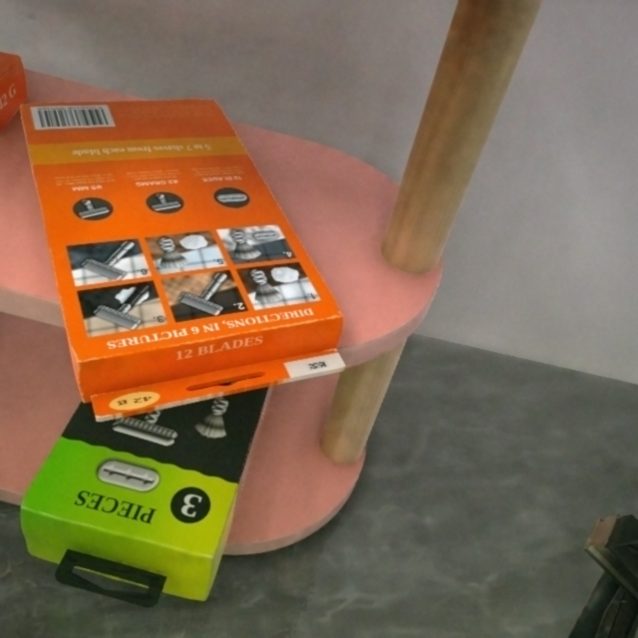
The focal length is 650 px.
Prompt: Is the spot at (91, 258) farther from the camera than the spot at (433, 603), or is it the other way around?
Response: spot at (433, 603)

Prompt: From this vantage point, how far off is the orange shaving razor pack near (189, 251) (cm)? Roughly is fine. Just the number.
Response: 26

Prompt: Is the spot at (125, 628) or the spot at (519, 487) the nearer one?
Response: spot at (125, 628)

